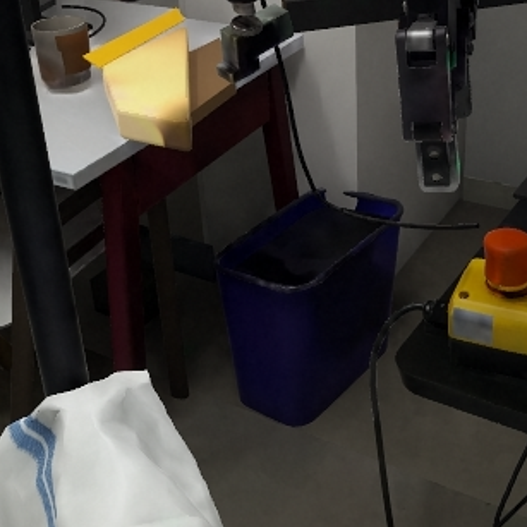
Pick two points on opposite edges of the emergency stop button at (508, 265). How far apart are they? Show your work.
Physical span ≈ 4.4 cm
Edge pixels: (508, 228), (508, 286)
Span in pixels = 286 - 228 = 58 px
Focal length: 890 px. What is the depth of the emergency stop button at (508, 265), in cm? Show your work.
Distance = focal length * physical span / span in pixels = 890 * 4.4 / 58 = 67.5 cm
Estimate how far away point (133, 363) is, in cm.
160.9
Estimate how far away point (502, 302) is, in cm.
67.7
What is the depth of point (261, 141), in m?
2.076
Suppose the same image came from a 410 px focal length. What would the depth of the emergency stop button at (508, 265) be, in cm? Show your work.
Distance = focal length * physical span / span in pixels = 410 * 4.4 / 58 = 31.1 cm
